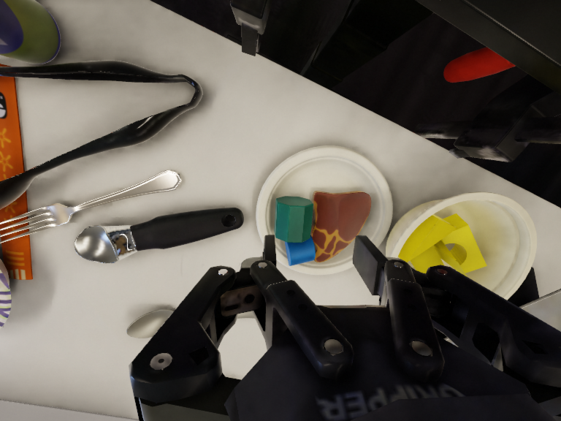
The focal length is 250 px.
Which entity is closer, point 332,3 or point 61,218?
point 61,218

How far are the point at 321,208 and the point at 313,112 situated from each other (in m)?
0.10

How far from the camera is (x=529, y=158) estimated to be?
1.08 metres

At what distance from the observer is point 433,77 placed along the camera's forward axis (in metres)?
0.95

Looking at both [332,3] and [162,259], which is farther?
[332,3]

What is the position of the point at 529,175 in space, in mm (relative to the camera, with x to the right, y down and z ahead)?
(1100, -153, 1104)

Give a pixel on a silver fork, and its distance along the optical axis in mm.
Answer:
(60, 215), 267 mm

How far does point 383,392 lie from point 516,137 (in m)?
0.20

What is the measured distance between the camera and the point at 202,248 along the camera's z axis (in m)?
0.29

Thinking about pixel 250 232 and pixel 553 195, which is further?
pixel 553 195

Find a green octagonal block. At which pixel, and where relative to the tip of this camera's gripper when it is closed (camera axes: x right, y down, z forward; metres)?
[292, 209], offset (-0.011, -0.025, 0.072)

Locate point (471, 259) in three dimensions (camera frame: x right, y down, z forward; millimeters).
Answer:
(214, 55, 280)

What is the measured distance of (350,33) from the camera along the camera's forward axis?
35.4cm

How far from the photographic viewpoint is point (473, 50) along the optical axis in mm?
932

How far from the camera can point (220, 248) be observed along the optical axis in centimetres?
29.6

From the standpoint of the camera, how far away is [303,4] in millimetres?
854

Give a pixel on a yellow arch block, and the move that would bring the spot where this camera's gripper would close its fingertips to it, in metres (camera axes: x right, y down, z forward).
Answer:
(470,259), offset (0.191, 0.031, 0.107)

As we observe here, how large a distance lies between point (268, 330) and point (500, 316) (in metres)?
0.09

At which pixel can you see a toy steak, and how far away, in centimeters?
[334, 230], 28.1 centimeters

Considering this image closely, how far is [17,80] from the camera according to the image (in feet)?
0.76

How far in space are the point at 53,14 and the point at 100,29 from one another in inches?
1.50
